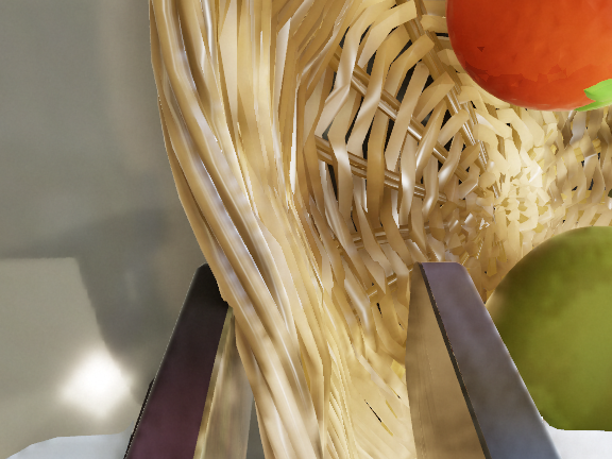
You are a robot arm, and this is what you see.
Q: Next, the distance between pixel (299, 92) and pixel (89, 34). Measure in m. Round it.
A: 0.04 meters
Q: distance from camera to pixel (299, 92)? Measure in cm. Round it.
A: 10 centimeters
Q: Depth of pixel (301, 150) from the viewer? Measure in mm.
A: 104 millimeters
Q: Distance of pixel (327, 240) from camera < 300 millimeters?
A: Yes
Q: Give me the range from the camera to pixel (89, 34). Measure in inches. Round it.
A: 4 inches
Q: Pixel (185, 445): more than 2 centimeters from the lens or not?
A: Yes
